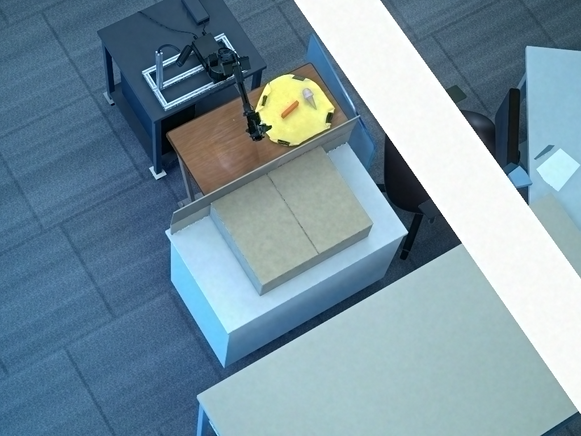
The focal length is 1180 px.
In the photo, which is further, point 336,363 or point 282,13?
point 282,13

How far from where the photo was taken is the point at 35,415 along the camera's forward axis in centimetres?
486.7

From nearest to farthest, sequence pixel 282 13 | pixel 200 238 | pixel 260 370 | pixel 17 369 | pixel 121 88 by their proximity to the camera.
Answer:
pixel 260 370, pixel 200 238, pixel 17 369, pixel 121 88, pixel 282 13

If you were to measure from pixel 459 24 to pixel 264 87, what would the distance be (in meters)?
1.444

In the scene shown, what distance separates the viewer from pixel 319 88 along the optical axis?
476.2cm

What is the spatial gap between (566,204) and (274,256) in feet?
4.032

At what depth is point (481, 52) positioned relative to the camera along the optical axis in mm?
5718

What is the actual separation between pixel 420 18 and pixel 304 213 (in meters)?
1.661

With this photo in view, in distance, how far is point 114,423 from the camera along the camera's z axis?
4.884 m

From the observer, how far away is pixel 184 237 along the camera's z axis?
4.592m

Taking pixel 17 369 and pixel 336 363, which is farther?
pixel 17 369

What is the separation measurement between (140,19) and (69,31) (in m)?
0.793

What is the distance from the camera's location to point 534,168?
4.814m

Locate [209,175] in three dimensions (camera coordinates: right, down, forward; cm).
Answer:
(-31.3, -16.3, 457.8)

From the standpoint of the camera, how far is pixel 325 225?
14.820ft

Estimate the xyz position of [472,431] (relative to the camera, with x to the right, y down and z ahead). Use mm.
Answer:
(653, 765, 4253)

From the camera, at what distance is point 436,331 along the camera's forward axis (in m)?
4.383
